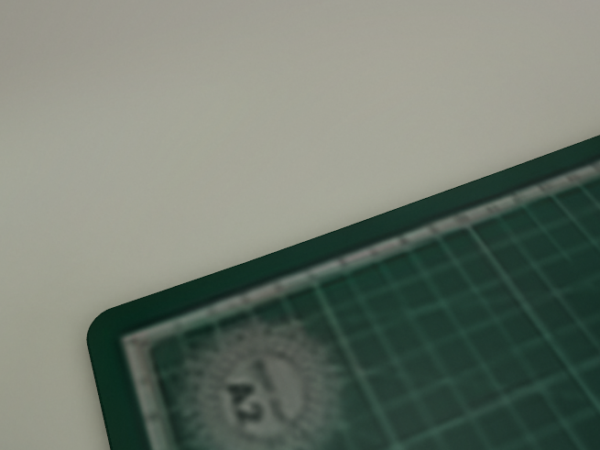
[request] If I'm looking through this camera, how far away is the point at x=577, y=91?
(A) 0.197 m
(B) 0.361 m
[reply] (A)
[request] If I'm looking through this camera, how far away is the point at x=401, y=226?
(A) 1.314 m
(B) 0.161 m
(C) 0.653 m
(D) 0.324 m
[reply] (B)
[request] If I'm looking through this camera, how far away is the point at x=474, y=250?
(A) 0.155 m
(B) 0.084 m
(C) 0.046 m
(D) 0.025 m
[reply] (A)
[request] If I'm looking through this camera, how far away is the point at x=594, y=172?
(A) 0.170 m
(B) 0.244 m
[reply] (A)
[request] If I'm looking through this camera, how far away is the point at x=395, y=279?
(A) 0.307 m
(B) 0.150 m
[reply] (B)
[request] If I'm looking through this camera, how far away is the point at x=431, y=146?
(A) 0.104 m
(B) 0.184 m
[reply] (B)
